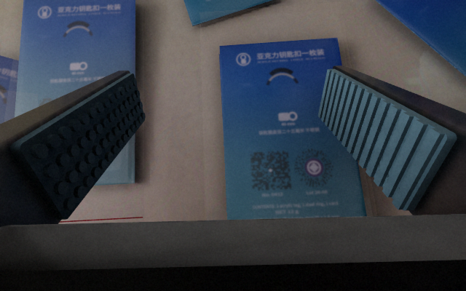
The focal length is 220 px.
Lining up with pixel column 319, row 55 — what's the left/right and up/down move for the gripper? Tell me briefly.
Move 5.9 cm right and 0.8 cm up to align with pixel column 319, row 55.

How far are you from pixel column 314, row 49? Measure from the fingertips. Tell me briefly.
About 7.5 cm straight-line.

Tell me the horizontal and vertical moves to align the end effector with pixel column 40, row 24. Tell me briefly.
Translate 13.4 cm left and 2.5 cm up.

